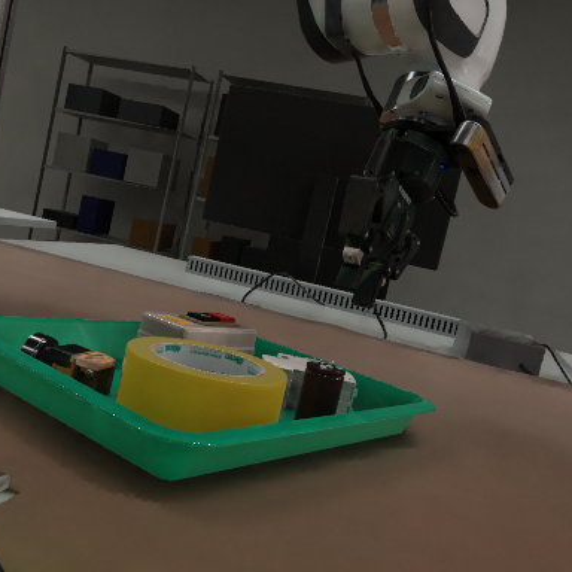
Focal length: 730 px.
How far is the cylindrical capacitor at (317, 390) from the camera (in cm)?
52.9
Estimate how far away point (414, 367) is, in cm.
98.4
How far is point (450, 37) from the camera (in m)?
0.69
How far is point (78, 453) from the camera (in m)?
0.41
